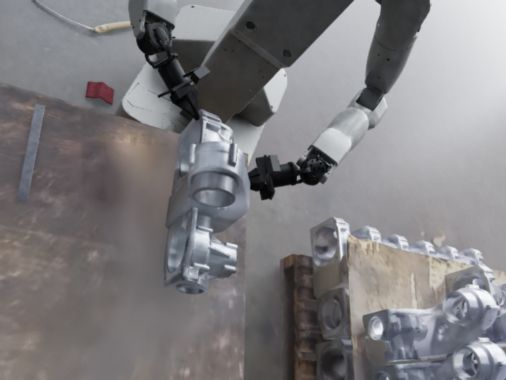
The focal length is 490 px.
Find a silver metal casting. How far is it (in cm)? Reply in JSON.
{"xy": [222, 196], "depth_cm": 114.1}
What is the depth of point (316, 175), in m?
1.27
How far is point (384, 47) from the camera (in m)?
1.33
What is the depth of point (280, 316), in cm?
199.8
